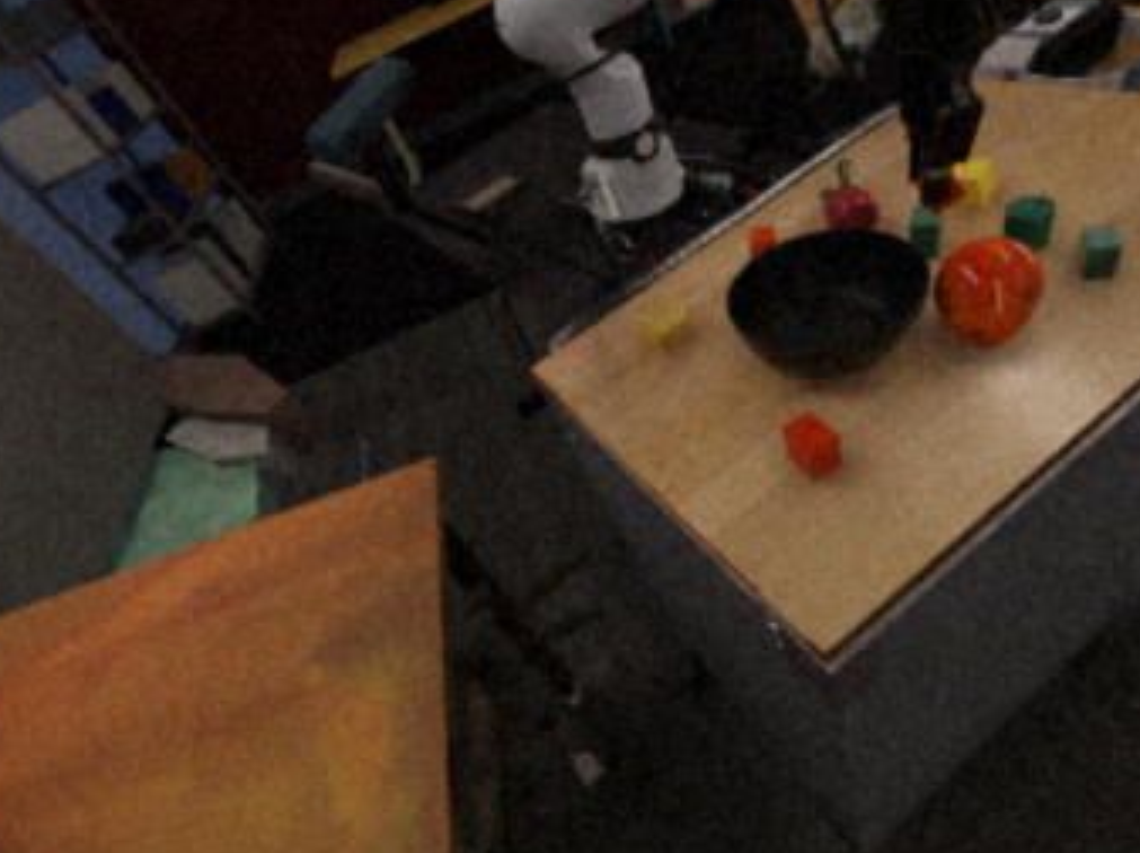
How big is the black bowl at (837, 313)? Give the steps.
True size ≈ 16.9 cm
Edges: (727, 304), (922, 304)
Apparent size = 922 - 727 = 195 px
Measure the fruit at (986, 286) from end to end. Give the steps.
True size ≈ 7.8 cm
Edges: (953, 253), (1024, 324)
Apparent size = √((1024 - 953)² + (324 - 253)²) = 100 px
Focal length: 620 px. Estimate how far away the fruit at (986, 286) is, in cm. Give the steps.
Distance = focal length × true size / apparent size = 620 × 7.8 / 100 = 48.4 cm
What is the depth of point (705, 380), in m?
0.613
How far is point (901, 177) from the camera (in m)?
0.727
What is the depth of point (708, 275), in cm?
72.7
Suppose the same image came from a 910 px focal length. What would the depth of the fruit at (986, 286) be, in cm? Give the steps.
Distance = focal length × true size / apparent size = 910 × 7.8 / 100 = 71.0 cm
